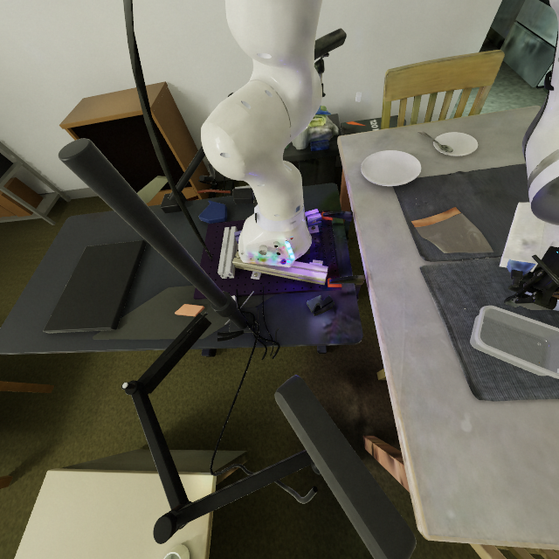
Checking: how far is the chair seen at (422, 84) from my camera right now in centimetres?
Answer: 92.1cm
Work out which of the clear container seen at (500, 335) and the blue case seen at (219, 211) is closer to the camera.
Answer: the clear container
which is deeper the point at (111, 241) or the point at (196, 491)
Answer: the point at (111, 241)
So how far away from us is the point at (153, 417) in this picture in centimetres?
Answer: 39.6cm
